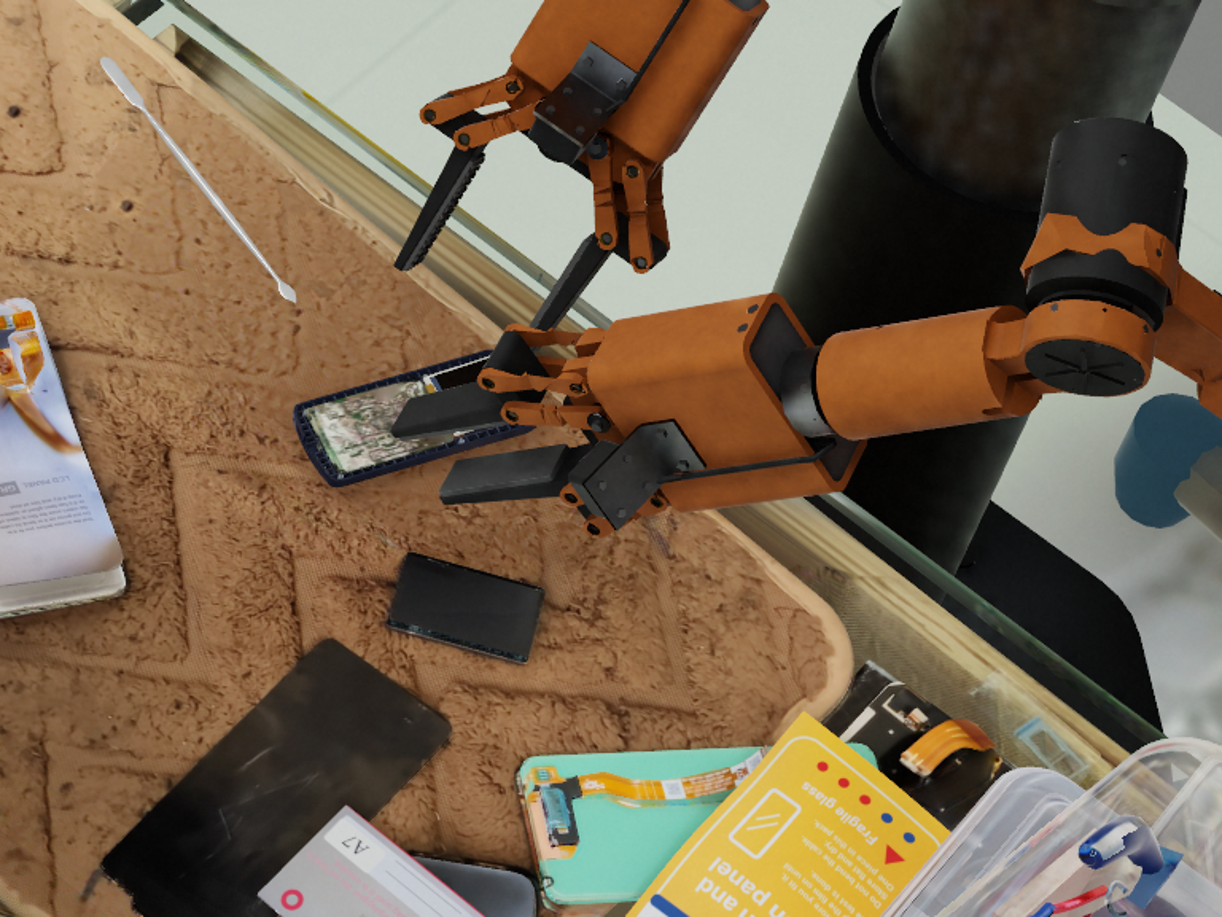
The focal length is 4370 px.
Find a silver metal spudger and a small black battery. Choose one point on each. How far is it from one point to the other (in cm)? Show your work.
Silver metal spudger: at (284, 290), depth ≈ 208.2 cm
Small black battery: at (502, 615), depth ≈ 199.6 cm
Difference across the image ≈ 18.5 cm
Depth difference = 208.2 − 199.6 = 8.6 cm
Straight-line distance = √(difference across the image² + depth difference²) = √(18.5² + 8.6²) = 20.4 cm
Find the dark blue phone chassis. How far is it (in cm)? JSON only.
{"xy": [381, 470], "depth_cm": 202.5}
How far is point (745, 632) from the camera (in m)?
2.025
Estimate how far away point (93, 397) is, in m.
2.025
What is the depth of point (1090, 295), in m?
1.668
